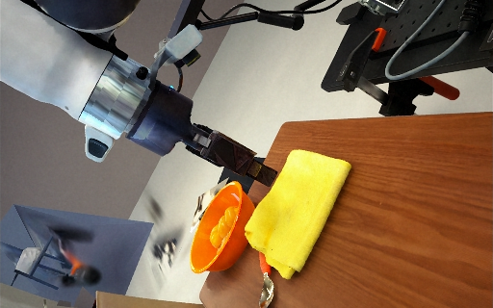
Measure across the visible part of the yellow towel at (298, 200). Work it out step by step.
True size ~ 15.6 cm
Opposite edges: (266, 261), (322, 155)
Apparent size = sqrt((322 - 266)**2 + (261 - 155)**2) = 120 px
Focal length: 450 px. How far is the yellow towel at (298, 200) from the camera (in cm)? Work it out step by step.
Distance = focal length * true size / apparent size = 450 * 15.6 / 120 = 58.5 cm
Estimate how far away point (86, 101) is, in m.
0.452
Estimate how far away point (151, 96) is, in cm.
47.5
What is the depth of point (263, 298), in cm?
56.5
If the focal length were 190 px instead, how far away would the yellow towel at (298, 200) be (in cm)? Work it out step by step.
Distance = focal length * true size / apparent size = 190 * 15.6 / 120 = 24.7 cm
